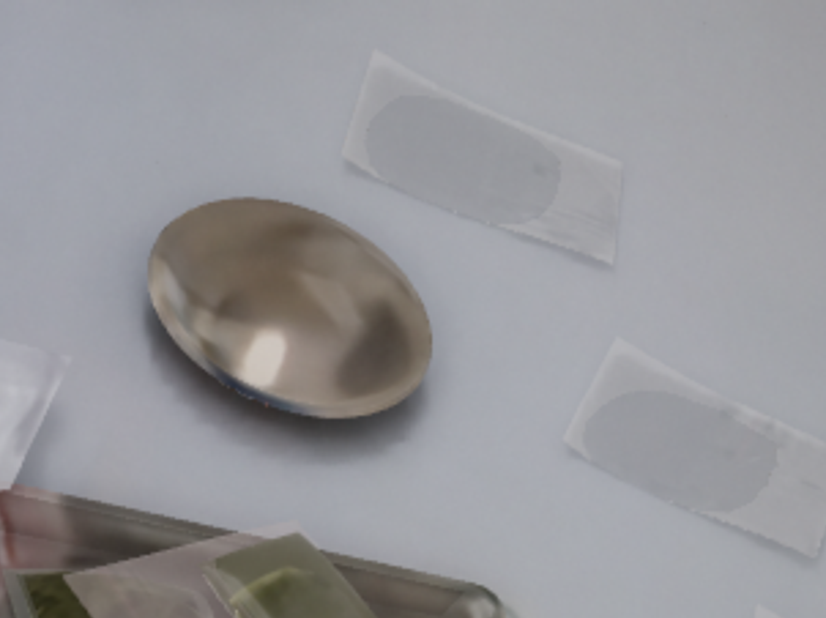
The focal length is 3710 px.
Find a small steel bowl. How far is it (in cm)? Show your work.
Location: (255, 310)
Opposite edges: (156, 240), (423, 374)
Size in pixels = sqrt((423 - 156)^2 + (374 - 240)^2) = 299 px
Physical size: about 9.0 cm
Distance = focal length * physical size / size in pixels = 3710 * 9.0 / 299 = 111.7 cm
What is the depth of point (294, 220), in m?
1.144
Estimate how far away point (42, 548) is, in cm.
103.1
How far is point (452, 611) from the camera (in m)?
1.072
